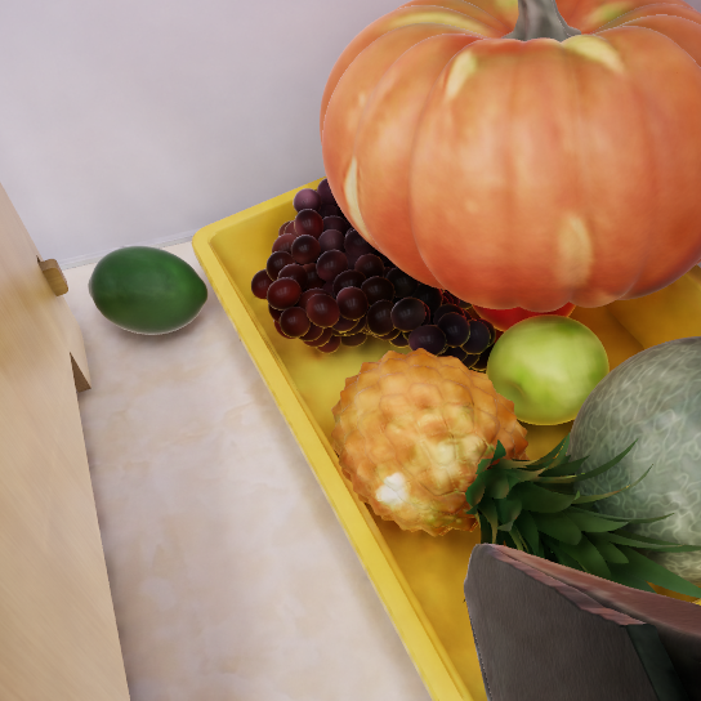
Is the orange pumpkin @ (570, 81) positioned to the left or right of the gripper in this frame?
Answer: I'd say right.
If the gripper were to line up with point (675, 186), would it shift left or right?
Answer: Right.
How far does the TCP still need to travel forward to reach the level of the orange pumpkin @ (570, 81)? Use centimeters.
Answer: Estimated 30.9cm.
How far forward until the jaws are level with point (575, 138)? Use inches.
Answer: About 11.5in.
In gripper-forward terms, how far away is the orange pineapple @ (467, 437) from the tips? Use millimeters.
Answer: Roughly 245mm ahead of the tips.
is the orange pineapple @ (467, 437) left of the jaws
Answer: no
